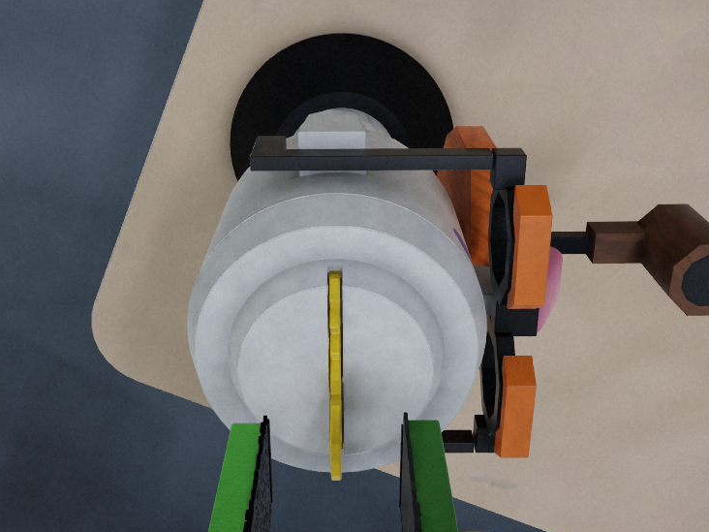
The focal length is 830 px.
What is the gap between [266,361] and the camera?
20.1cm

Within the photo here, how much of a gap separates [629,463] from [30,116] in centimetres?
111.9

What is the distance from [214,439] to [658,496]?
1178mm

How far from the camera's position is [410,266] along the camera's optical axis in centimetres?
20.0

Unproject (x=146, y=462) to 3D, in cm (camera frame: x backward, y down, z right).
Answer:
(-157.0, 37.4, -39.5)

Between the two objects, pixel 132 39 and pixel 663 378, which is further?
pixel 132 39

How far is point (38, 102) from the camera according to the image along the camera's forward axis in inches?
50.63

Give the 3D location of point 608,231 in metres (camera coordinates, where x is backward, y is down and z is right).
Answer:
(-0.274, -0.012, 0.084)

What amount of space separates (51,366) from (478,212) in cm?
136.9

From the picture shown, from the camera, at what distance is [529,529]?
1641mm

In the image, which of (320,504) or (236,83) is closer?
(236,83)

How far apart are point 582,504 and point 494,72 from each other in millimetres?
254

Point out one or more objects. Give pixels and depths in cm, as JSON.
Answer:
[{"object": "glasses", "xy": [520, 299], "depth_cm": 20.9}, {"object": "key", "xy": [335, 397], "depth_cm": 19.9}, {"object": "pipe", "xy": [694, 252], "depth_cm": 24.7}]

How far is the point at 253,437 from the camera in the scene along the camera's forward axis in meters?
0.163

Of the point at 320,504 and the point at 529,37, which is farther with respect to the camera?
the point at 320,504

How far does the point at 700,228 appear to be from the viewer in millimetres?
258

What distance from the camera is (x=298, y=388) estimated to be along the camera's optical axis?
20.4 centimetres

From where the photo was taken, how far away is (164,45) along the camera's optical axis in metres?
1.251
